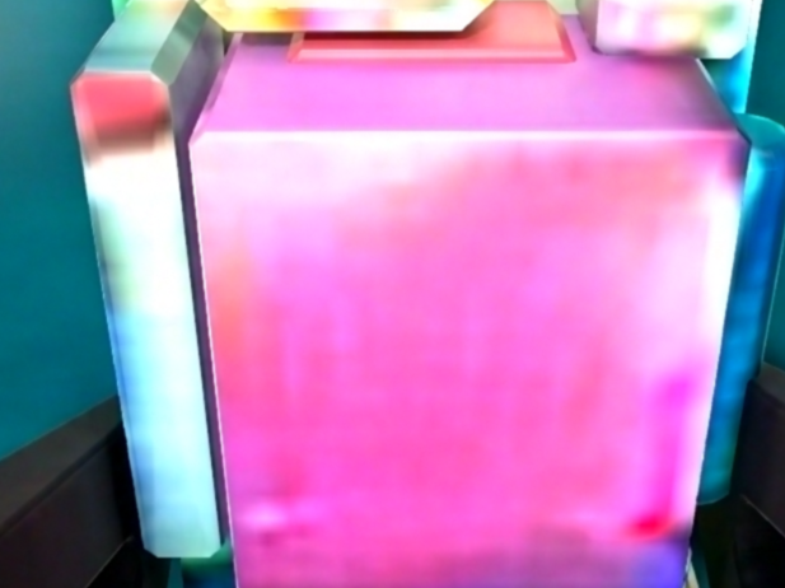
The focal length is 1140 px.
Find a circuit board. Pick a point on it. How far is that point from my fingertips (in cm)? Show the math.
Where the fingertips would meet: at (433, 423), depth: about 10.7 cm
Circuit board: at (325, 107), depth: about 7.0 cm
Ahead = object depth - fingertip depth = 7.0 - 10.7 = -3.7 cm
Right of the fingertips: about -0.7 cm
Down from the fingertips: about -2.5 cm
Total distance = sqrt(ahead^2 + right^2 + down^2) = sqrt((-3.7)^2 + (-0.7)^2 + (-2.5)^2) = 4.5 cm
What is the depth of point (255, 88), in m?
0.073
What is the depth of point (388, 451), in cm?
7.9
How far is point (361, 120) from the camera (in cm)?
6.9
